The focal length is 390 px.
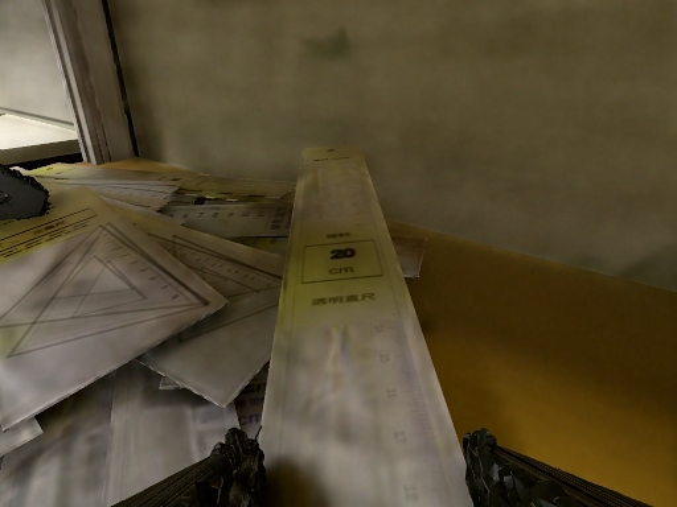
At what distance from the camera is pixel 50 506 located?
0.103 meters

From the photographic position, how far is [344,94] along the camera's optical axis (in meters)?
0.300

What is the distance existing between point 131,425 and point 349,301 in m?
0.080

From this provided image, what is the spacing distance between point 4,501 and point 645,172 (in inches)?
12.08

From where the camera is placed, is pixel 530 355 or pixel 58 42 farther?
pixel 58 42

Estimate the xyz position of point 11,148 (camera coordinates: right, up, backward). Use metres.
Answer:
(-0.319, 0.102, -0.382)

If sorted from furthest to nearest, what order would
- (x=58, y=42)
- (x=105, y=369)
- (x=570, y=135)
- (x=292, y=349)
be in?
(x=58, y=42) → (x=570, y=135) → (x=105, y=369) → (x=292, y=349)

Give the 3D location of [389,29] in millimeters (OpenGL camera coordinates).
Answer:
(34, 151, -265)

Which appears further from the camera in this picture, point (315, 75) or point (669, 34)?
point (315, 75)

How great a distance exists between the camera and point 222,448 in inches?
1.98

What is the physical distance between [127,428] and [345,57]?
0.883ft

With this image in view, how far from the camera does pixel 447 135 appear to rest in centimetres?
27.1

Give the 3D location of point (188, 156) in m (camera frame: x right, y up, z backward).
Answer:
(-0.164, 0.106, -0.428)

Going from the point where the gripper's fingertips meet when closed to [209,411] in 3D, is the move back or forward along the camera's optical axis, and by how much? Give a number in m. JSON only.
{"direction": "forward", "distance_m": 0.062}

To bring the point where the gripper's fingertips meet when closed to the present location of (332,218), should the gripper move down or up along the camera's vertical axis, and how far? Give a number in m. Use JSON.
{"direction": "up", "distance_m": 0.053}

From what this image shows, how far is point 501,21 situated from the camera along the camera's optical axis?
229mm

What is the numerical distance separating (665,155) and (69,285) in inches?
12.01

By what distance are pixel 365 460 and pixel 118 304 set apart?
128 mm

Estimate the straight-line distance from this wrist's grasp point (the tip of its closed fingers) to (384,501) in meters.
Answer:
0.006

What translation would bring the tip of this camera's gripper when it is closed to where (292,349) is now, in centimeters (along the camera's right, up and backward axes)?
(-1.5, 1.5, -2.8)

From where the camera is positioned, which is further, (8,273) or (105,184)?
(105,184)

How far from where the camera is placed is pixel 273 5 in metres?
0.304

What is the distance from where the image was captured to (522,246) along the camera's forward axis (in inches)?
10.70

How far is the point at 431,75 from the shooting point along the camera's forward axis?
26.1 cm

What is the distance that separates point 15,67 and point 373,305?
2.063 feet

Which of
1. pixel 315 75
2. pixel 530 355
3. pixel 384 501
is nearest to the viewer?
pixel 384 501

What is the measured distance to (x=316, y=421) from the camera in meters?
0.077
